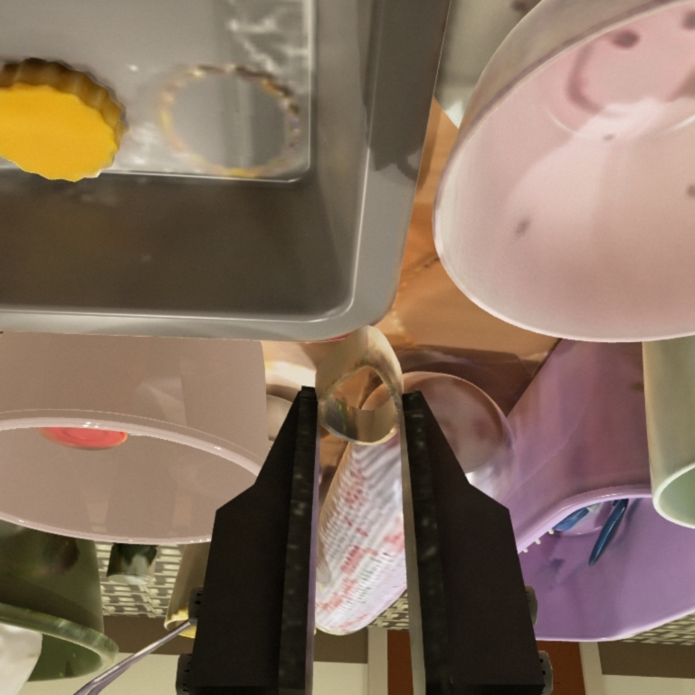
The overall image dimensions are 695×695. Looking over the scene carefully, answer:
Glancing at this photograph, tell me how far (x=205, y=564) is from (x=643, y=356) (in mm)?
271

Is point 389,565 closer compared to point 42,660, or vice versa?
point 389,565

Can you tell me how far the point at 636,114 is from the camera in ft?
0.523

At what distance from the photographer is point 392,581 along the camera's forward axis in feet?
1.318

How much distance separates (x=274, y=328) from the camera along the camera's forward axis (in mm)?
228

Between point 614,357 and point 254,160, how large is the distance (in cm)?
16.3

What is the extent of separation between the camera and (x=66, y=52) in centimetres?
19.6

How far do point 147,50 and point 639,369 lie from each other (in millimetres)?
212

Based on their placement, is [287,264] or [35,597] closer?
[287,264]

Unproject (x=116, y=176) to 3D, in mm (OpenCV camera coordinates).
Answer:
(-73, -54, 234)

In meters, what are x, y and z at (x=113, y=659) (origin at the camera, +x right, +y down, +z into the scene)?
(-0.114, 0.152, 0.364)

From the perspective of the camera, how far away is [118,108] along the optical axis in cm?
21.1

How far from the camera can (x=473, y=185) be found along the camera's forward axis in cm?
15.1

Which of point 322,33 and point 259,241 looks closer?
point 322,33

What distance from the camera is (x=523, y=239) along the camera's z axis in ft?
0.536

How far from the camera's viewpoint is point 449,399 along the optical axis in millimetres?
318

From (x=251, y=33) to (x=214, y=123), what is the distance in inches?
1.31
